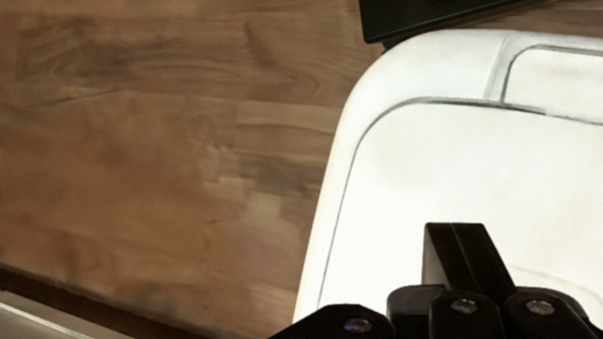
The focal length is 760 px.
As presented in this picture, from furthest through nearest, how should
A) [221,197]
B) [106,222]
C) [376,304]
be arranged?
1. [106,222]
2. [221,197]
3. [376,304]

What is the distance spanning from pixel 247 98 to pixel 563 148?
0.951m

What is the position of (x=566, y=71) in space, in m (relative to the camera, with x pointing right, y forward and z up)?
(0.139, 0.389, 0.051)

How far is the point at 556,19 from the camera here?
3.178ft

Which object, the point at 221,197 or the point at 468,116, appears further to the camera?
the point at 221,197

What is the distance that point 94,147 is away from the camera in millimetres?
1547

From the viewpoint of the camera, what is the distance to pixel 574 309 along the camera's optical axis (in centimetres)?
13.6

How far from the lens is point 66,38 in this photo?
1.604m

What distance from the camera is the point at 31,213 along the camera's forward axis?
1.677m

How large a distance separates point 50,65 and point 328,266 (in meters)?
1.310

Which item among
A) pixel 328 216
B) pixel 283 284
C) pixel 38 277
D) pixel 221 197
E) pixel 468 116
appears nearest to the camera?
pixel 468 116

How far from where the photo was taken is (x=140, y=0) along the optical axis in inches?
57.60

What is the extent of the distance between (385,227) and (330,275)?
55mm

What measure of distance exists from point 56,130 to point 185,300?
500 mm

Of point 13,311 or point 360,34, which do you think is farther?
point 13,311

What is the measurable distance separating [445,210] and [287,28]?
2.850 ft

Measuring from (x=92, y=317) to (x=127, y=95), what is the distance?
454mm

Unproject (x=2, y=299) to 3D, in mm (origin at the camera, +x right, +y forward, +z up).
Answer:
(-569, 1474, -248)

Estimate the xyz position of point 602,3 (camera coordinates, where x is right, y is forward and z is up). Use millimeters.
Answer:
(378, 933, 208)

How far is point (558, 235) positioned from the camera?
0.373m

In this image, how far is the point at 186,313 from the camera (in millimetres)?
1385

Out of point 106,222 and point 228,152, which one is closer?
point 228,152

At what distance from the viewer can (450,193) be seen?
417 millimetres
